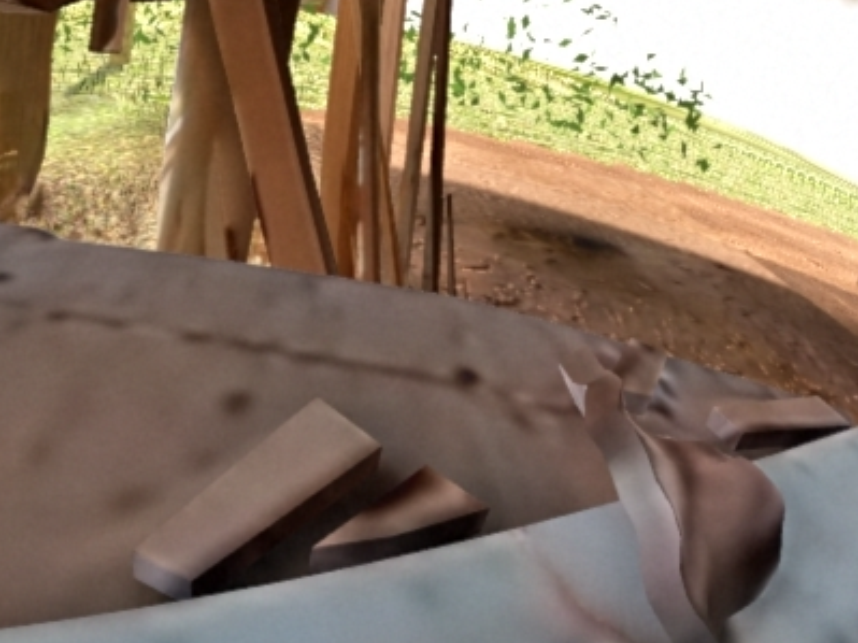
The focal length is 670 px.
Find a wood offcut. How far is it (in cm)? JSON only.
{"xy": [239, 530], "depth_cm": 7.0}
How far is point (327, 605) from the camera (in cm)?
6.1
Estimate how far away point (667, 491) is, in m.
0.062
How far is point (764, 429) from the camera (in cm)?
12.0
